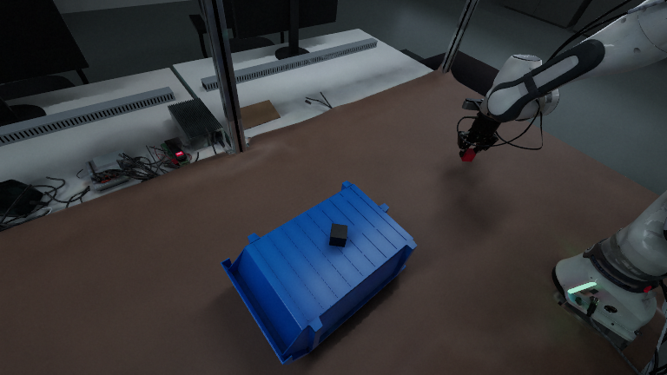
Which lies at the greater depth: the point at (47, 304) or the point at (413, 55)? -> The point at (413, 55).
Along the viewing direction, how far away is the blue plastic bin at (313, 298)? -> 550 mm.
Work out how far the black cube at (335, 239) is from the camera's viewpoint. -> 605 mm.
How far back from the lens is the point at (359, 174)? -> 1000 mm.
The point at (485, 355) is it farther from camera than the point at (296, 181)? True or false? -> False.
